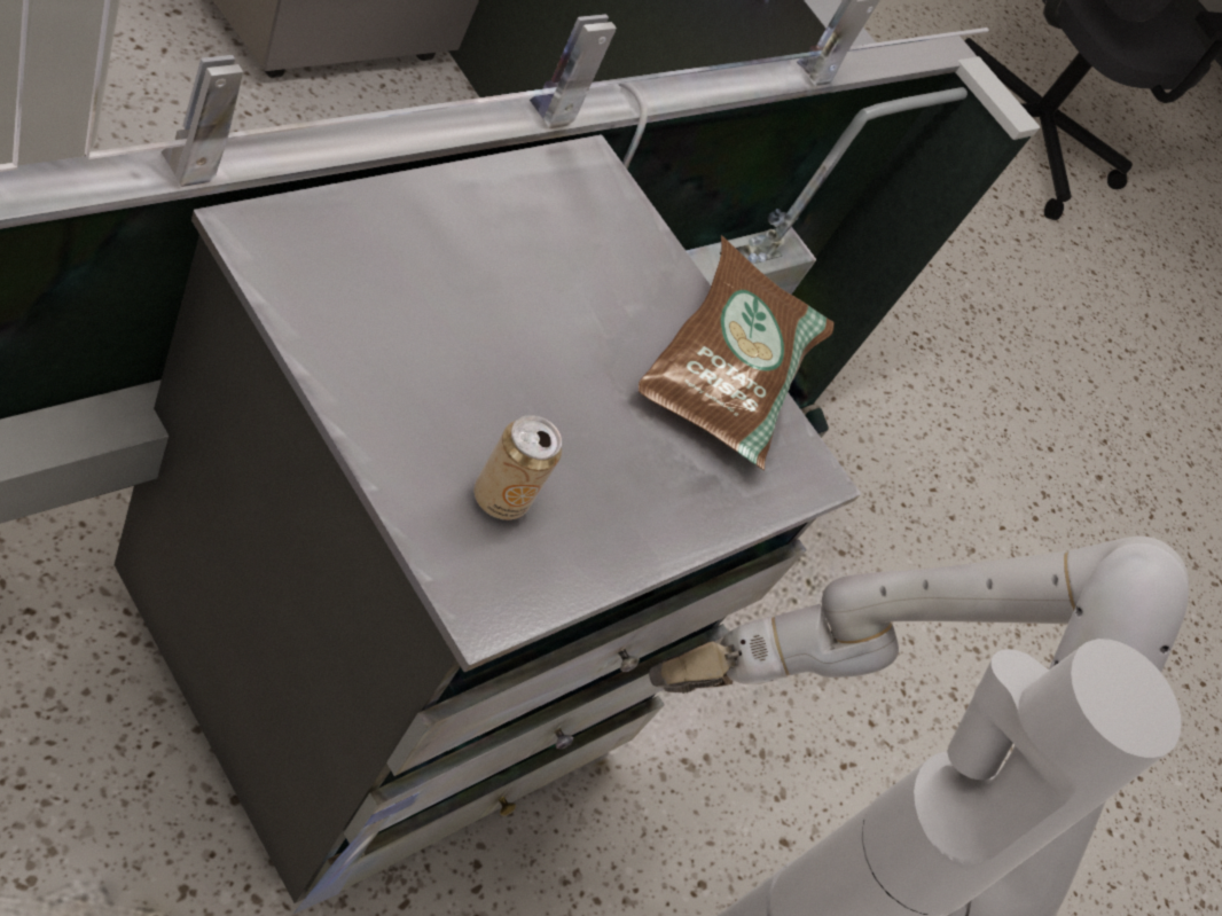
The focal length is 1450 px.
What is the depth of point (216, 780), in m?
2.15
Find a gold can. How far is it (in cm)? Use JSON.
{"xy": [522, 468], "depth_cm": 150.7}
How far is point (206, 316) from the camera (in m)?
1.71
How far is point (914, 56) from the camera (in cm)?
248.2
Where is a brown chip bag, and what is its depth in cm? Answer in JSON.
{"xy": [745, 380], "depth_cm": 177.9}
